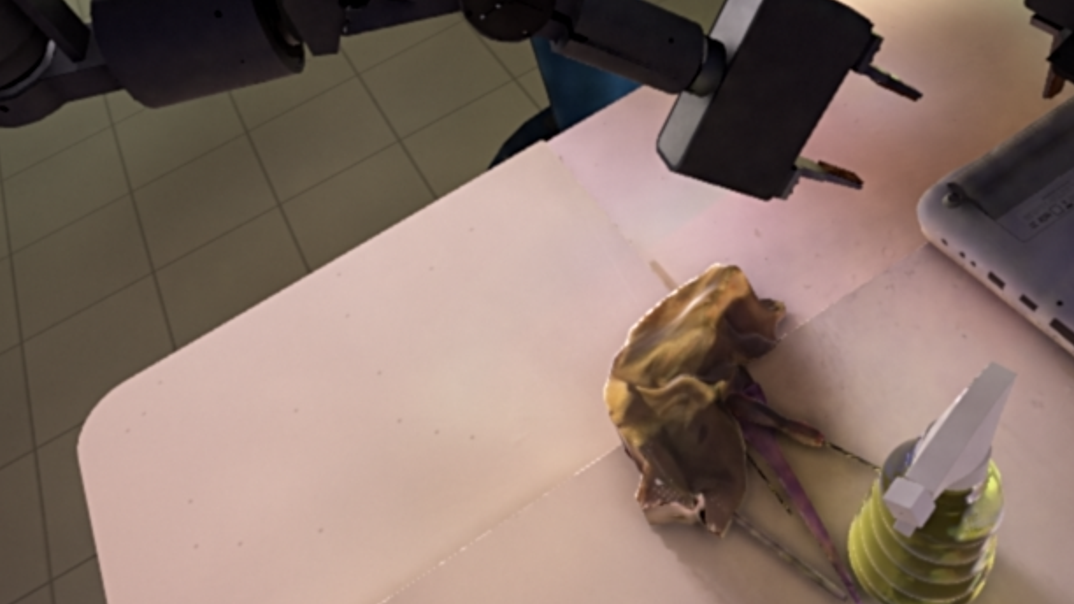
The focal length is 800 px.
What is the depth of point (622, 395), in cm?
57.4
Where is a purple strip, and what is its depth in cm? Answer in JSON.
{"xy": [766, 439], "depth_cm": 58.6}
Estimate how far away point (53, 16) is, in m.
0.45
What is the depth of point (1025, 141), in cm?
63.4
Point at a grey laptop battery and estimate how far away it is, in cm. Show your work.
Location: (1025, 174)
Opposite edges: (1039, 121), (1070, 168)
Size in the image = √((1070 − 1039)² + (168 − 121)²) = 56 px
Actual size ≈ 4.7 cm
Depth = focal length × actual size ÷ size in the image = 800 × 4.7 ÷ 56 = 67.1 cm
